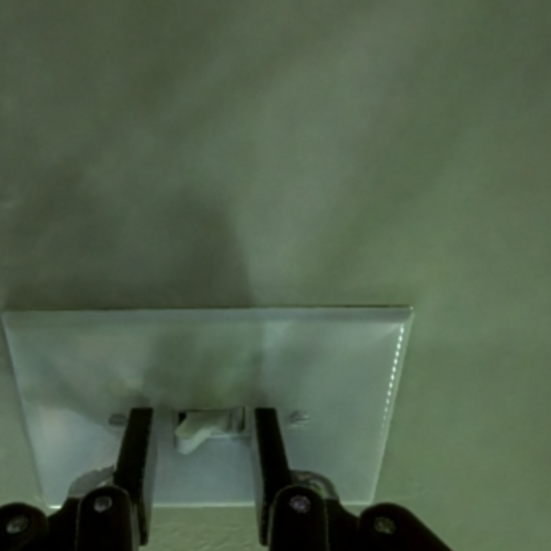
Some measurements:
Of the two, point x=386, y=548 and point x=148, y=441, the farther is point x=148, y=441.
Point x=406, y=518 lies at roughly 10.0 cm from the camera.
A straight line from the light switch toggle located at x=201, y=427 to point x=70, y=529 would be 5.3 cm long.
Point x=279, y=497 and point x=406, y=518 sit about 2.8 cm from each other.
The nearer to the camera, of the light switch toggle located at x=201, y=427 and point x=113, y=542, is point x=113, y=542.
